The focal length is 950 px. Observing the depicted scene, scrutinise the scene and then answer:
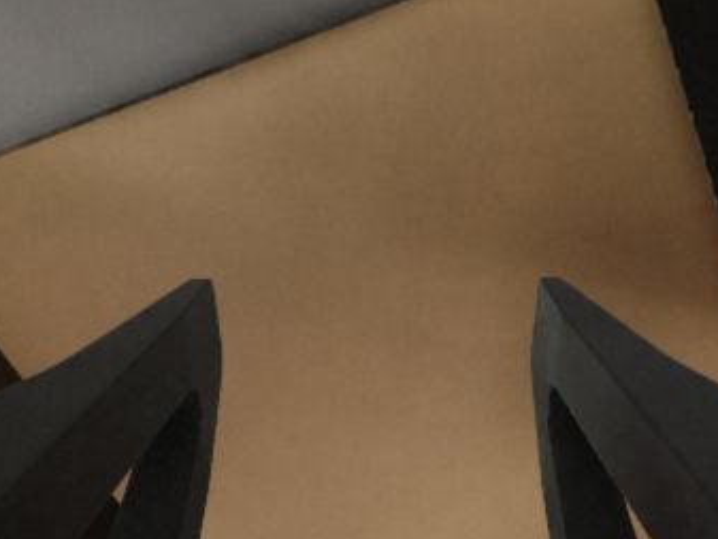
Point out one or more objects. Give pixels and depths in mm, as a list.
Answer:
- black strip (716,11): 235 mm

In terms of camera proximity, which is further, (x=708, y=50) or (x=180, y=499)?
(x=708, y=50)

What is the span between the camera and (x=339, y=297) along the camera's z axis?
29.1 cm

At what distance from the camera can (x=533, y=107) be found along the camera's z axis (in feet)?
0.834

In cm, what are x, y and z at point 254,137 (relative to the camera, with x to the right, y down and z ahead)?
(-2.9, -3.6, 26.2)

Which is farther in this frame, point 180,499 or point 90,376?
point 180,499

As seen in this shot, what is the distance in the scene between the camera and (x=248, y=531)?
35.1 cm

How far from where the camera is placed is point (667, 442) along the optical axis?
69 mm

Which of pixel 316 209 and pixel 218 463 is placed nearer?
pixel 316 209

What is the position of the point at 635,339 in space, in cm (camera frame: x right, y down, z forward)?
(2.7, 0.7, 9.3)

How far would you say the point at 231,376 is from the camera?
310mm

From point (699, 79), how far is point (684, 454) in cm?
19.9

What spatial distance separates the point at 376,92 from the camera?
25.3 centimetres

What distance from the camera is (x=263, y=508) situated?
344 millimetres

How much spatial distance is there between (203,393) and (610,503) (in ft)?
0.162

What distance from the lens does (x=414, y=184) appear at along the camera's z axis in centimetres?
26.8

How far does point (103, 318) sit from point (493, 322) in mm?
121
